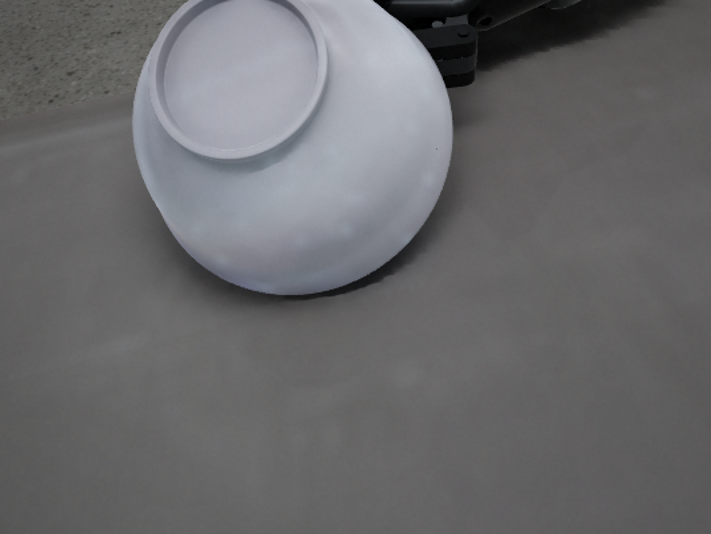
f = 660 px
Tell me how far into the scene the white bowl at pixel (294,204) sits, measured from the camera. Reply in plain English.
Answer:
From where the picture was taken, the white bowl at pixel (294,204) is about 21.9 cm away.
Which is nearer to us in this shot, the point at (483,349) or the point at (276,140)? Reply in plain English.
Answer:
Out of the point at (483,349) and the point at (276,140), closest to the camera is the point at (276,140).
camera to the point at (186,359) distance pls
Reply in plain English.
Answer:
Measured from the camera, the point at (186,359) is 25.5 cm away.
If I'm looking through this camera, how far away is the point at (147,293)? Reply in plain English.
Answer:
The point at (147,293) is at a depth of 27.6 cm.
